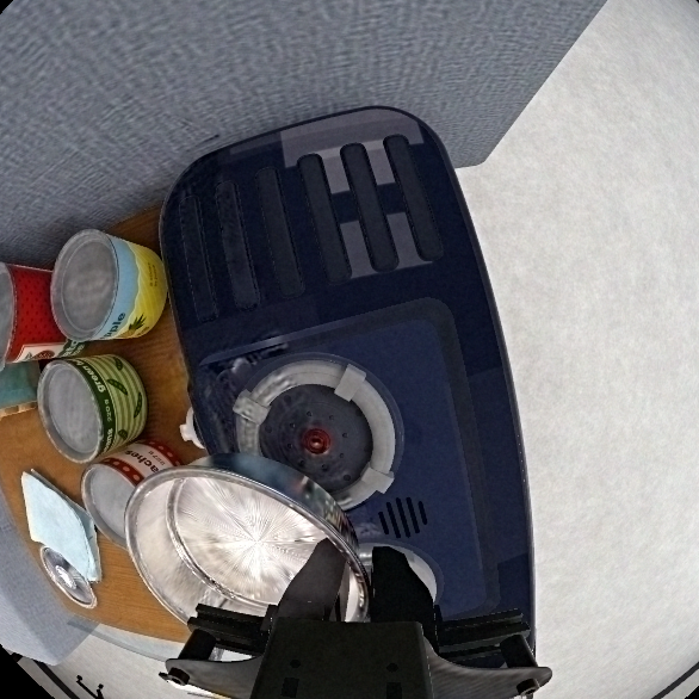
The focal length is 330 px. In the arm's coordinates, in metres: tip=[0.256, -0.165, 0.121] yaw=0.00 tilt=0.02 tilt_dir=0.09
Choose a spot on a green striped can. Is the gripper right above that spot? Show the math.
Green striped can: pixel (127, 382)
Where the gripper would land: (361, 502)
Gap right in the picture ≈ -0.159 m
Gap up in the picture ≈ 0.055 m
Picture right, in the arm's axes = (cos(yaw), sin(yaw)) = (cos(0.00), sin(0.00)) = (1.000, 0.000)
Picture up, in the arm's axes = (-sin(yaw), cos(yaw)) = (0.000, 1.000)
Move = gap right · picture right + gap up · picture up = -0.159 · (1.000, 0.000) + 0.055 · (0.000, 1.000) = (-0.159, 0.055) m
New position = tip + move = (0.256, -0.165) + (-0.159, 0.055) = (0.097, -0.110) m
Length of the move = √((-0.159)² + 0.055²) = 0.168 m
Lined up (within 0.02 m)? 0.168 ≥ 0.02, so no
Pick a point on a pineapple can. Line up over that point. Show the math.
Pineapple can: pixel (130, 308)
Where the gripper would land: (361, 502)
Gap right in the picture ≈ -0.137 m
Gap up in the picture ≈ 0.103 m
Picture right, in the arm's axes = (cos(yaw), sin(yaw)) = (cos(0.00), sin(0.00)) = (1.000, 0.000)
Picture up, in the arm's axes = (-sin(yaw), cos(yaw)) = (0.000, 1.000)
Move = gap right · picture right + gap up · picture up = -0.137 · (1.000, 0.000) + 0.103 · (0.000, 1.000) = (-0.137, 0.103) m
New position = tip + move = (0.256, -0.165) + (-0.137, 0.103) = (0.119, -0.062) m
Length of the move = √((-0.137)² + 0.103²) = 0.171 m
Lined up to begin with (within 0.02 m)? 0.171 ≥ 0.02, so no
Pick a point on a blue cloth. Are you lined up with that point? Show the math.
Blue cloth: pixel (75, 533)
Where the gripper would land: (361, 502)
Gap right in the picture ≈ -0.283 m
Gap up in the picture ≈ -0.109 m
Picture right, in the arm's axes = (cos(yaw), sin(yaw)) = (cos(0.00), sin(0.00)) = (1.000, 0.000)
Picture up, in the arm's axes = (-sin(yaw), cos(yaw)) = (0.000, 1.000)
Move = gap right · picture right + gap up · picture up = -0.283 · (1.000, 0.000) + (-0.109) · (0.000, 1.000) = (-0.283, -0.109) m
New position = tip + move = (0.256, -0.165) + (-0.283, -0.109) = (-0.027, -0.274) m
Length of the move = √((-0.283)² + (-0.109)²) = 0.303 m
Lined up (within 0.02 m)? 0.303 ≥ 0.02, so no
